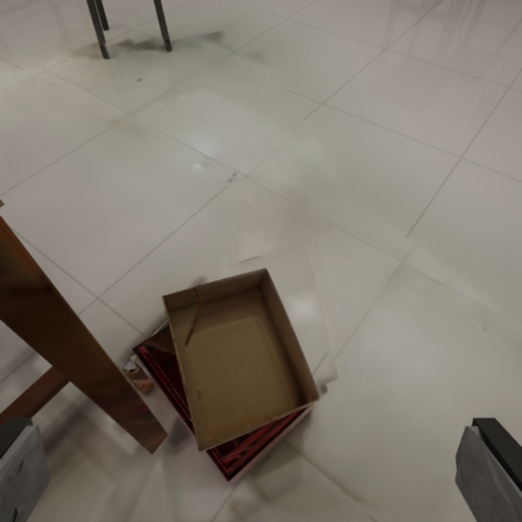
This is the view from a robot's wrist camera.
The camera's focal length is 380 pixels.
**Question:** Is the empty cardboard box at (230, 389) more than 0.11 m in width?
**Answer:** yes

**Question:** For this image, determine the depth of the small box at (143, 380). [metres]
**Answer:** 0.871 m

